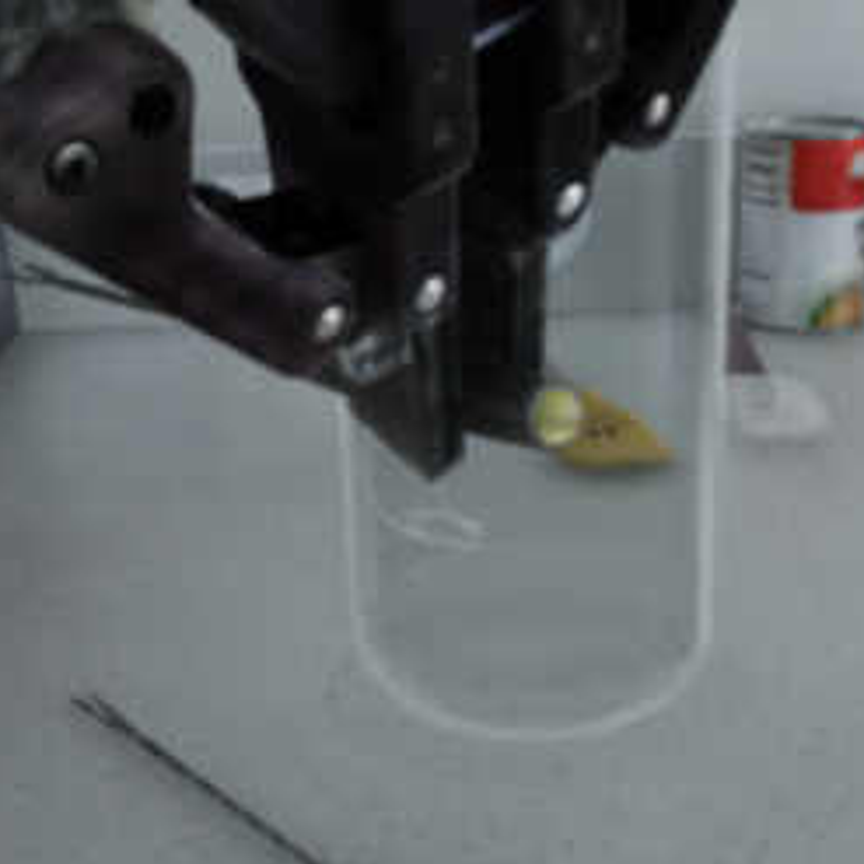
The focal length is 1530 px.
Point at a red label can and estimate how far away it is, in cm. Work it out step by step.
Position in the image: (785, 243)
Edges: (801, 332), (811, 119)
Apparent span = √((811 - 801)² + (332 - 119)²) = 213 px
True span ≈ 12.6 cm
Distance = focal length · true span / apparent span = 1530 · 12.6 / 213 = 90.5 cm
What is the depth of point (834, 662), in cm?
50.2
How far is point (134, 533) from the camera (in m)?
0.62
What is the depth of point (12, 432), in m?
0.74
